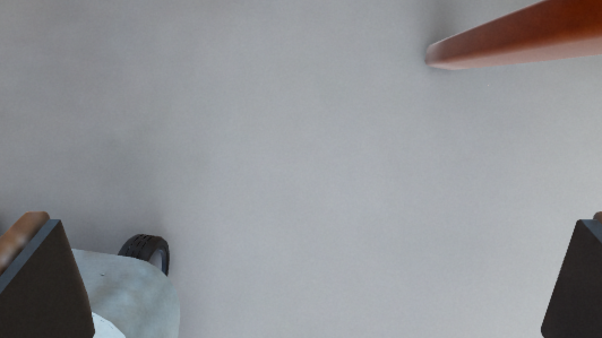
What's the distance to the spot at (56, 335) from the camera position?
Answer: Roughly 0.077m.
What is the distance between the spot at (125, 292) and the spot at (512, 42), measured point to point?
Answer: Roughly 0.501m.
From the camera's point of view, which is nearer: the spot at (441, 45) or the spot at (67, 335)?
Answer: The spot at (67, 335).
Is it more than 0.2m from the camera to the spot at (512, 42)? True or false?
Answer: True.
